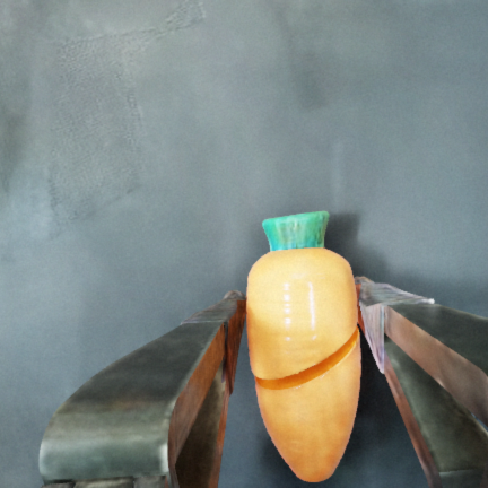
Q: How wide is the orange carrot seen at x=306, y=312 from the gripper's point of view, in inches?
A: 1.2 in
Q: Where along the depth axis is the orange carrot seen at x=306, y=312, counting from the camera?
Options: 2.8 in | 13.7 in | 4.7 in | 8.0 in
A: 4.7 in
